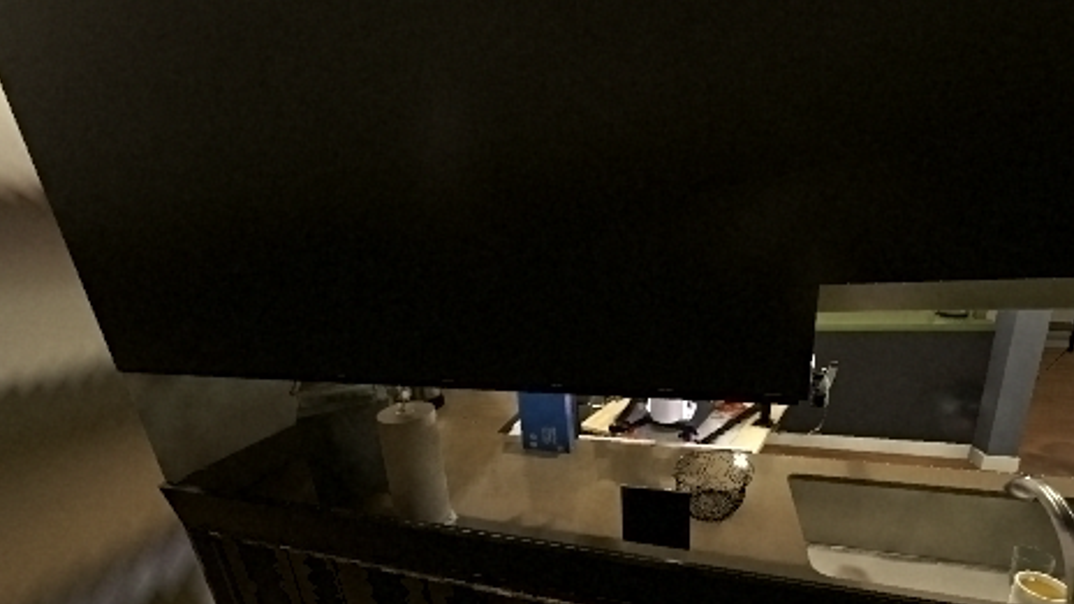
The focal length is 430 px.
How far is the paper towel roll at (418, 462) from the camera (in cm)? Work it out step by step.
Physical span ~ 12.1 cm
Edge pixels: (387, 468), (441, 459)
Span in pixels = sqrt((441 - 387)**2 + (468 - 459)**2) = 55 px
Depth = focal length * physical span / span in pixels = 430 * 12.1 / 55 = 94.6 cm
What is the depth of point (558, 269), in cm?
65.4
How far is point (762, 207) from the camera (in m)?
0.551
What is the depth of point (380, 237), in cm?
72.7
